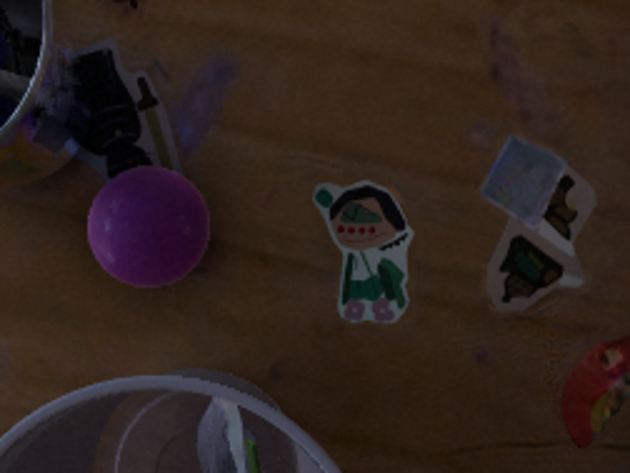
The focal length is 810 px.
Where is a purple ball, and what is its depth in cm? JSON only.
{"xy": [161, 221], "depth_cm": 30.6}
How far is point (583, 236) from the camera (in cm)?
35.3
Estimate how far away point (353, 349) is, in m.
0.347
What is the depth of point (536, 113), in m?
0.360
